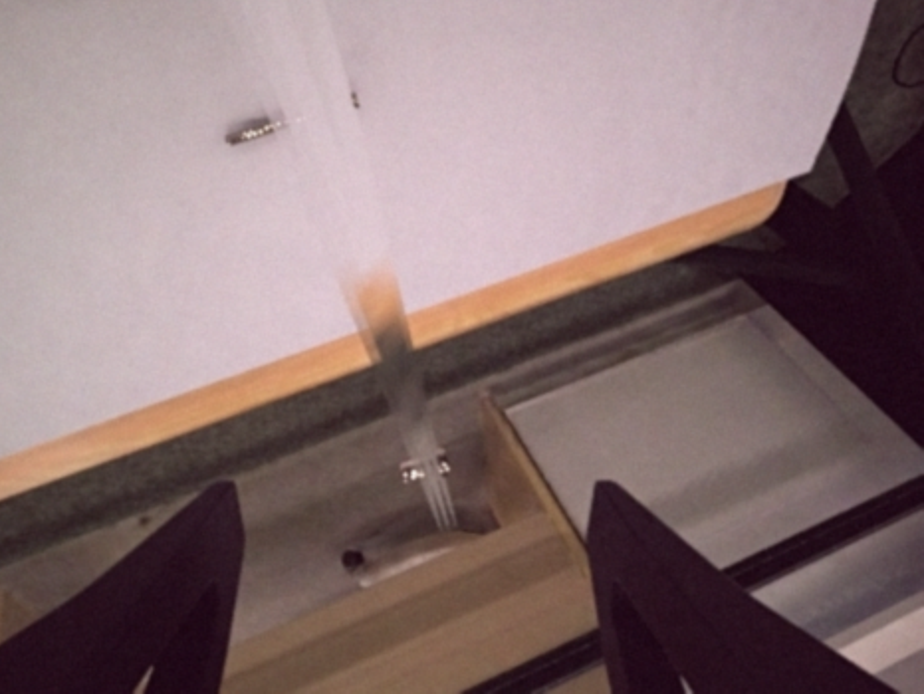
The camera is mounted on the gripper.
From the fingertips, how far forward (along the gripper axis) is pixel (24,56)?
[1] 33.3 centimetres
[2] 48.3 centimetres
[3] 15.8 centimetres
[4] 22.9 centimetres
4
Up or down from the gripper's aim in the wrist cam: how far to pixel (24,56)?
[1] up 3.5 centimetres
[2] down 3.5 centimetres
1
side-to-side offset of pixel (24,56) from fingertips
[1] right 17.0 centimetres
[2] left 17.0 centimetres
2
